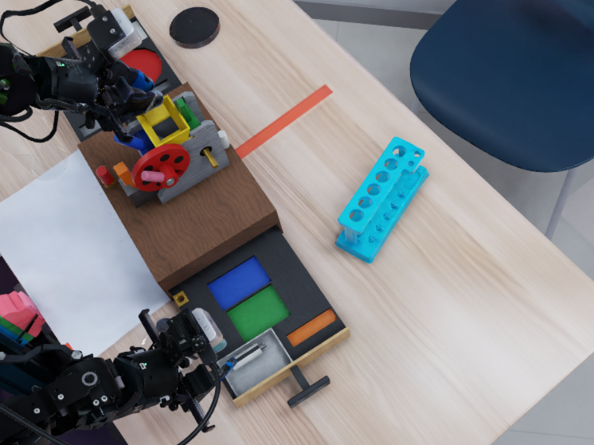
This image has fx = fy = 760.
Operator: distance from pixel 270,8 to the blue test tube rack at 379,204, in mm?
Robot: The Euclidean distance from pixel 270,8 to the blue test tube rack at 379,204 measures 434mm.
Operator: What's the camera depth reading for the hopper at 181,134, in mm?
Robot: The camera's distance to the hopper at 181,134 comes out to 922mm.
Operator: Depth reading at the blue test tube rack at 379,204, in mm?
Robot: Measured from the camera, the blue test tube rack at 379,204 is 995mm away.
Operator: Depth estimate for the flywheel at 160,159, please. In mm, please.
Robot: The flywheel at 160,159 sits 921mm from the camera.
